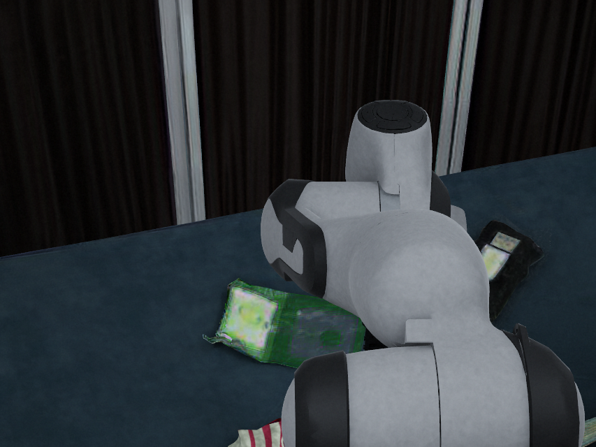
1. whats closer to the camera point (235, 170) or point (237, 330)
a. point (237, 330)
b. point (235, 170)
a. point (237, 330)
2. Depth estimate for point (45, 84), please.
a. 7.6 meters
b. 2.3 meters
c. 3.5 meters
d. 5.1 meters
b. 2.3 meters
3. Which is at a greater distance from the camera, point (44, 267) or point (2, 246)?
a. point (44, 267)
b. point (2, 246)
b. point (2, 246)
